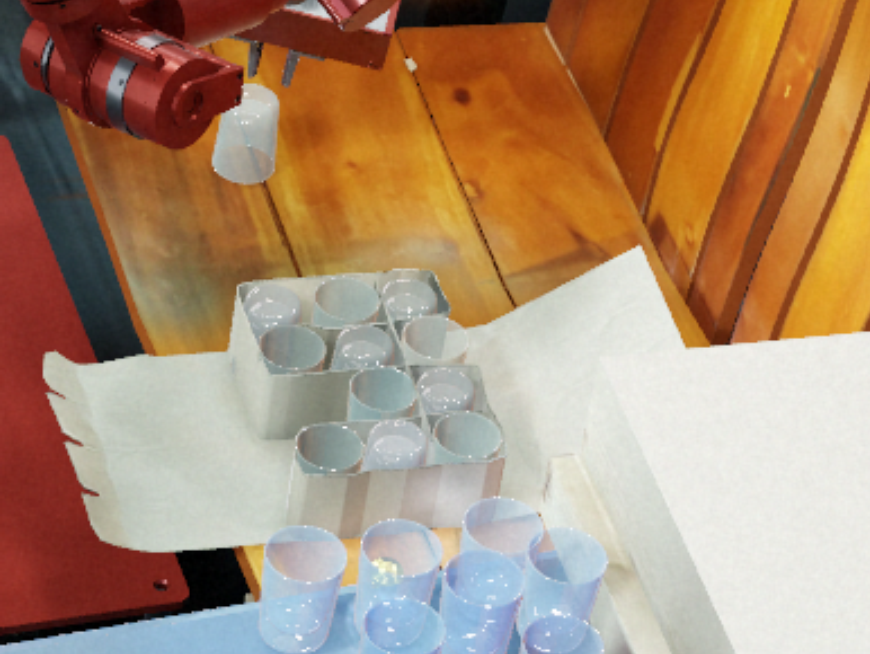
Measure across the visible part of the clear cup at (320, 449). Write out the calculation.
Real span ≈ 4.9 cm
Opposite edges: (295, 449), (364, 449)
Span in the image = 364 − 295 = 69 px
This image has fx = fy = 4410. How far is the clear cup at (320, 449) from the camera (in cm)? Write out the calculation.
Depth = focal length × real span ÷ span in the image = 4410 × 4.9 ÷ 69 = 313.2 cm
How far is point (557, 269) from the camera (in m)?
3.421
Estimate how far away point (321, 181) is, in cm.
345.5
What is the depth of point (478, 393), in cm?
321.6
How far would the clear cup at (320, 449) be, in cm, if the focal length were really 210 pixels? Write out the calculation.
Depth = focal length × real span ÷ span in the image = 210 × 4.9 ÷ 69 = 14.9 cm
